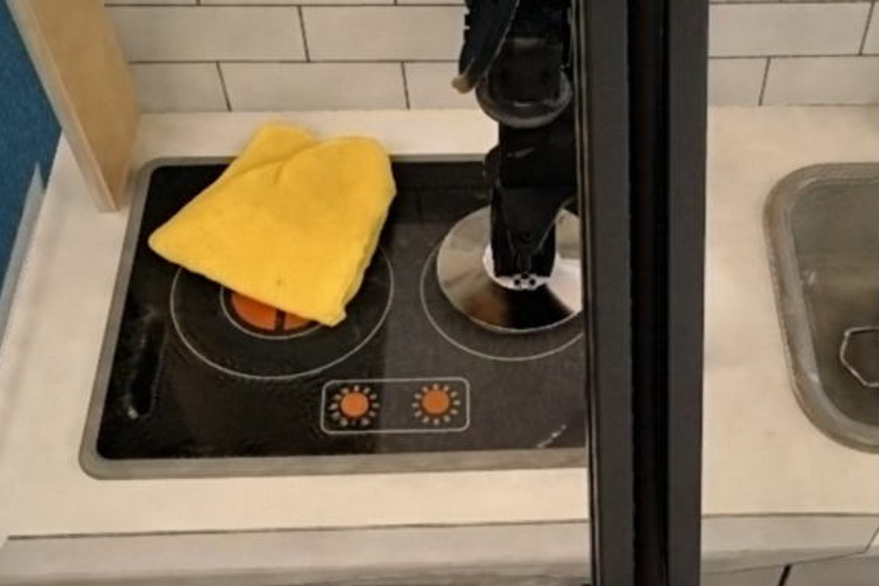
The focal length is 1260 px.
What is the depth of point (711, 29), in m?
0.668
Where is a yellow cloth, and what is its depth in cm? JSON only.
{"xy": [307, 221], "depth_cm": 62.9}
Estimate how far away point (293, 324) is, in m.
0.613
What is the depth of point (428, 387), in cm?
59.5
